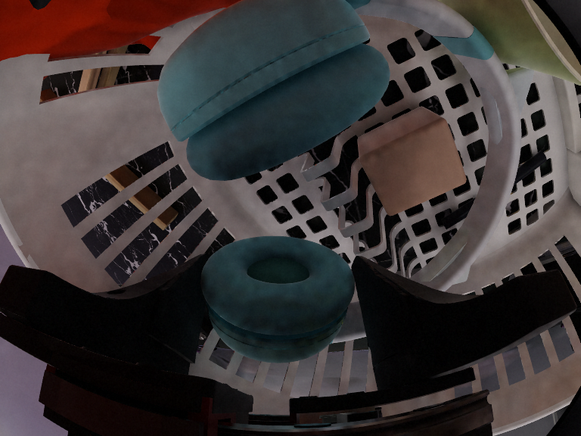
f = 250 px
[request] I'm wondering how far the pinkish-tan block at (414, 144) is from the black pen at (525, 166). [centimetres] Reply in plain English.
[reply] Between the black pen at (525, 166) and the pinkish-tan block at (414, 144), the distance is 12.0 centimetres.
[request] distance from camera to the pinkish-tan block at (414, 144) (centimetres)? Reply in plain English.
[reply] The pinkish-tan block at (414, 144) appears at a camera distance of 11.8 centimetres.
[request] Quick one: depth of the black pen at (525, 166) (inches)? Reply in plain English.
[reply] Relative to the camera, the black pen at (525, 166) sits at a depth of 5.4 inches.
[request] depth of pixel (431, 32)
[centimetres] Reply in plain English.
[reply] The z-distance from the camera to pixel (431, 32) is 7.6 centimetres.
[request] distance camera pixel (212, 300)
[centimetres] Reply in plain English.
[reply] Seen from the camera, pixel (212, 300) lies at a depth of 10.0 centimetres.
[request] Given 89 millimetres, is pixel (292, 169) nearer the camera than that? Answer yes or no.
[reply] no
